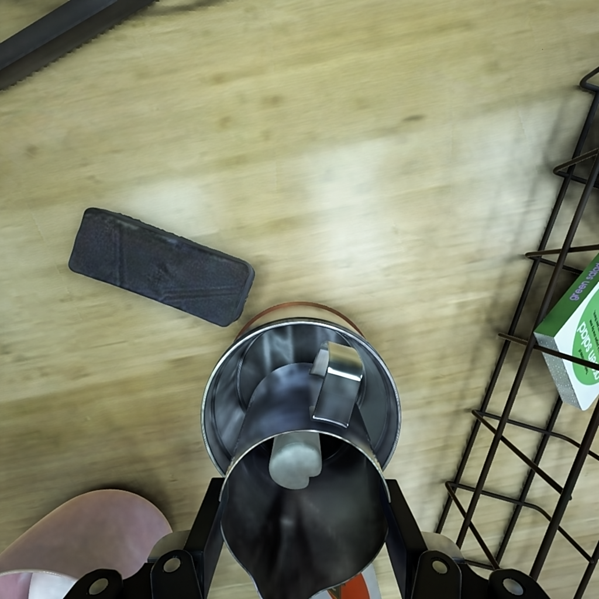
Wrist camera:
The dark grey rectangular block @ <150, 252> - right of the hand or not? Reply YES or NO.
NO
Gripper-frame vertical error to the black wire rack @ <536, 257>? Measure in cm.
Up by 11.2 centimeters
What's the approach distance from the fingertips to the black wire rack @ <536, 257>? Measure in cm.
11.5 centimeters
Determine the vertical component, in the gripper camera image, of the dark grey rectangular block @ <150, 252>'s offset from the gripper's pointing line. Measure in cm.
Up by 11.4 centimeters
Advance the TCP 20 centimeters along its approach direction: would it remain short of the dark grey rectangular block @ <150, 252>? Reply YES or NO.
NO
